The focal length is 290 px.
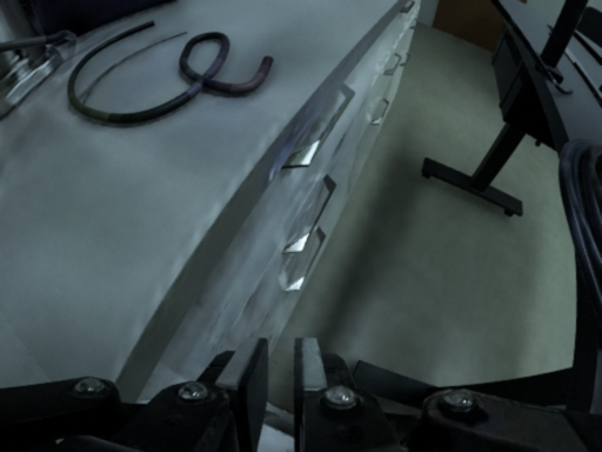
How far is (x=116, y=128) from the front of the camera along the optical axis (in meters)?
0.200

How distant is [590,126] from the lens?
18.3cm

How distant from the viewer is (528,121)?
492 mm

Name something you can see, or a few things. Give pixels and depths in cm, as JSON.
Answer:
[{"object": "drawer", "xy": [389, 72], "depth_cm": 72.5}]

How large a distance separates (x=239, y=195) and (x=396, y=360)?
0.996m

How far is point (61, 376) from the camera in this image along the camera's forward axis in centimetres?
10.7

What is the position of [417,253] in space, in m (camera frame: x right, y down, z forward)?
(0.492, 0.116, 1.163)

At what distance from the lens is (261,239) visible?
0.322m

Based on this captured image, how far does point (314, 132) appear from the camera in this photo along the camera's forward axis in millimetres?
345

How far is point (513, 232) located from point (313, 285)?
1.065 meters

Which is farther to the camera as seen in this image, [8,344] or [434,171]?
[434,171]

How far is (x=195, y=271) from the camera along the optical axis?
0.159 meters

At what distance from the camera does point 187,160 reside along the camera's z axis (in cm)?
18.1

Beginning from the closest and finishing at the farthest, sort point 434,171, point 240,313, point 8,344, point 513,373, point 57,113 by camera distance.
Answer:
point 8,344, point 57,113, point 240,313, point 513,373, point 434,171

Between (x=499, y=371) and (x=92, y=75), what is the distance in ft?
4.764

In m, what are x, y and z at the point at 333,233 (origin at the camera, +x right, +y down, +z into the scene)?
(0.133, 0.031, 1.201)

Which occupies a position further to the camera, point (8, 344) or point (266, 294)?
point (266, 294)

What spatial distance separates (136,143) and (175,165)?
4.8cm
